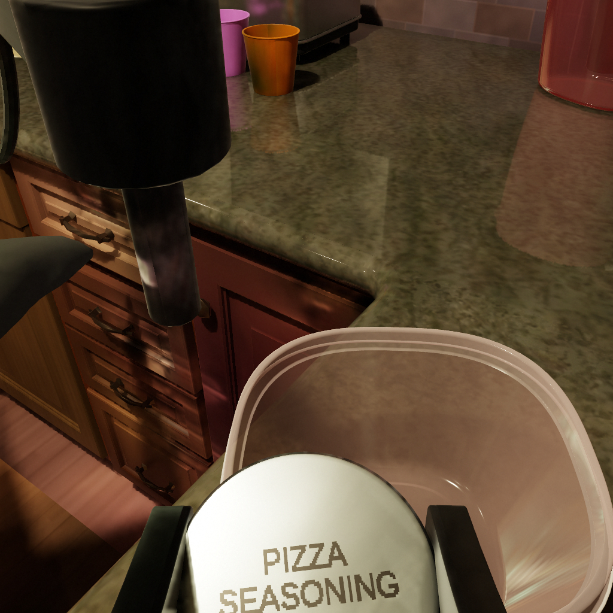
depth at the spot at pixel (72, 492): 142.3 cm
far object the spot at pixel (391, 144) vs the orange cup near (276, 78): the orange cup near (276, 78)
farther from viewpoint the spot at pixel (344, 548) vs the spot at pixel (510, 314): the spot at pixel (510, 314)
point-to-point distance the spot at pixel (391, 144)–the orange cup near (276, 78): 22.6 cm
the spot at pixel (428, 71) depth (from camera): 95.6 cm
